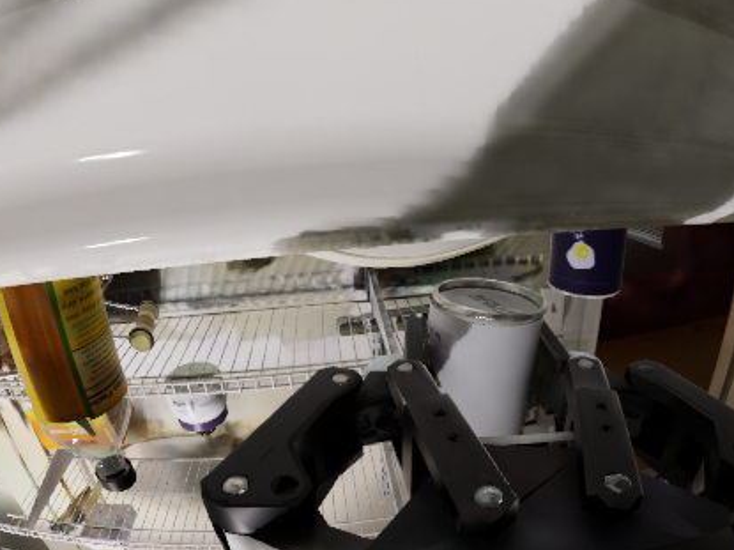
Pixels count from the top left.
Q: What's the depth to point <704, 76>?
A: Around 56 mm.
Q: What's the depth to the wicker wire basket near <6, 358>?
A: Around 257 mm.
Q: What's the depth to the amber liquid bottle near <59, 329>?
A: Around 197 mm.
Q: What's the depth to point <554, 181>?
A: Around 79 mm.
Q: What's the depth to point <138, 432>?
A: Around 966 mm.
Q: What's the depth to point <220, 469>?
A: Around 81 mm.
